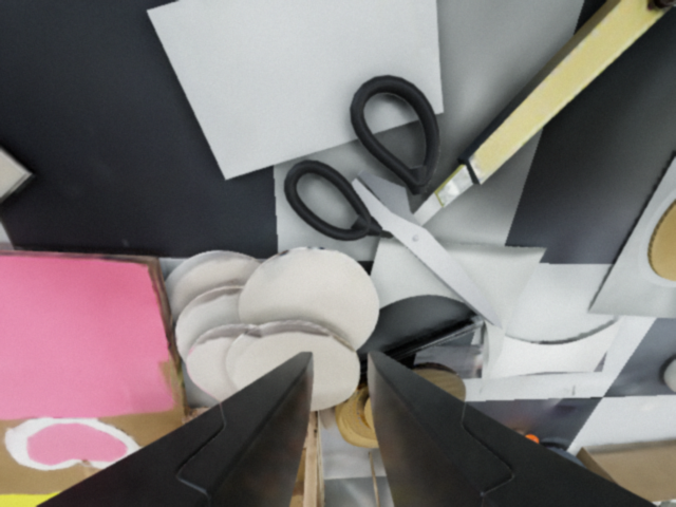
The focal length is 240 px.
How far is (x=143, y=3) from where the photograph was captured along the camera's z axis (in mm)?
97

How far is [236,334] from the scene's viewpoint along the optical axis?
13.1cm

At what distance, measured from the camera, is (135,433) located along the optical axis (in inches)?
6.95

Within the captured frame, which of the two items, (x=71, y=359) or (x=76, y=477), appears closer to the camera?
(x=71, y=359)

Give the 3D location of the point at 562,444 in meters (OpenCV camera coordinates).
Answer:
(0.223, 0.189, 0.239)

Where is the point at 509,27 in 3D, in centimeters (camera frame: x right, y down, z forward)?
(7.8, -10.2, 10.9)

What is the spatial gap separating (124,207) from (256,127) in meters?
0.083

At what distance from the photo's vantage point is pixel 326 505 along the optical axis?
0.746 ft

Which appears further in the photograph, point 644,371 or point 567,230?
point 644,371

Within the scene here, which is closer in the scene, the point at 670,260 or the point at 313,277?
the point at 313,277

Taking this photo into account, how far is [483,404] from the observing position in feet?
0.679

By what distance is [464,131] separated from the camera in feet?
0.406

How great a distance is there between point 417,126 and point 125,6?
133 mm

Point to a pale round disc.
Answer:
(204, 356)

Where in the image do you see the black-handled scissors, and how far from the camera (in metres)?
[413, 233], 0.131 metres

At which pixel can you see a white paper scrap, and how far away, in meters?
[596, 344], 0.183 meters

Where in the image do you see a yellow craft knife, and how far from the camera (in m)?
[475,166], 0.119 m

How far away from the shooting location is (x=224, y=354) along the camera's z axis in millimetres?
138

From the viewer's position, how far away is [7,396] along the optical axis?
0.511 feet

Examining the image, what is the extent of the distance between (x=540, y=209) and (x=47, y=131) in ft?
0.849

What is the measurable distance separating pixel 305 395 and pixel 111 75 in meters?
0.152
